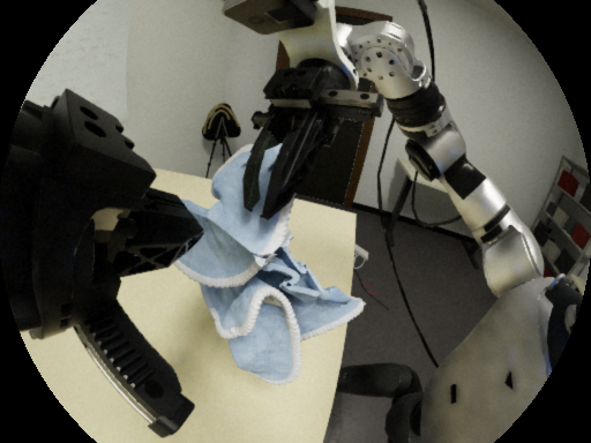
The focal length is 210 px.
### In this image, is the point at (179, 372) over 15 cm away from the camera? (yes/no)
Yes.

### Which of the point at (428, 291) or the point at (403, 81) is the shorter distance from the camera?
Between the point at (428, 291) and the point at (403, 81), the one closer to the camera is the point at (403, 81).

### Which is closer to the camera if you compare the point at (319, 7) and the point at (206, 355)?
Looking at the point at (319, 7) and the point at (206, 355), what sits nearer the lens is the point at (319, 7).

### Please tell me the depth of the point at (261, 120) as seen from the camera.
The point at (261, 120) is at a depth of 16.0 cm.

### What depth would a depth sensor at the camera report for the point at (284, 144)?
Along the camera's viewing axis, the point at (284, 144) is 11.6 cm out.

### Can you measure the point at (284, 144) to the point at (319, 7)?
The distance separating the point at (284, 144) and the point at (319, 7) is roughly 9.3 cm.

